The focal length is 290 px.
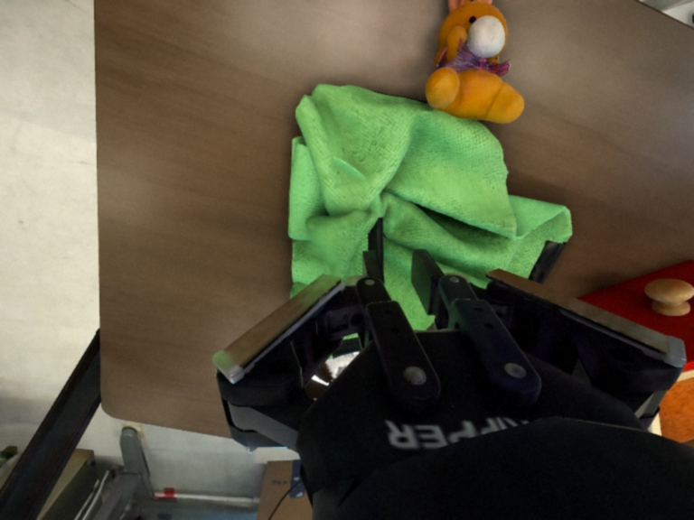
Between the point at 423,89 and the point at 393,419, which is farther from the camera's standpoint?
the point at 423,89

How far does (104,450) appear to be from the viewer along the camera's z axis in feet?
4.494

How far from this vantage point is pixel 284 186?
209mm

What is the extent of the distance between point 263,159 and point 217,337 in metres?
0.162

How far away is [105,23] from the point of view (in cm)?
16.9

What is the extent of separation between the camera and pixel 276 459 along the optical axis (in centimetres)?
144.2

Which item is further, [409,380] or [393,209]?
[393,209]

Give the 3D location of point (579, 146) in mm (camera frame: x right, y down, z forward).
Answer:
(162, -79, 204)

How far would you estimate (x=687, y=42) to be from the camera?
181 millimetres

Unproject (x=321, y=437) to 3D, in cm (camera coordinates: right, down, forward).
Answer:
(-0.6, 4.0, 6.5)

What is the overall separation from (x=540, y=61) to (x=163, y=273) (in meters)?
0.305

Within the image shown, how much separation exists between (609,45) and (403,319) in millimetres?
225

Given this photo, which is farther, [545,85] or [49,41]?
[49,41]

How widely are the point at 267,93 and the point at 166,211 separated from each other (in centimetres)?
11.2

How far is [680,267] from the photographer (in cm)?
23.6

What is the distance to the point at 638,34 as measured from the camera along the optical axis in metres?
0.178

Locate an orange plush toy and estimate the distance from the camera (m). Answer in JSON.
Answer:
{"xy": [464, 83], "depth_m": 0.161}

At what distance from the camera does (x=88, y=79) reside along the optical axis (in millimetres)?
771
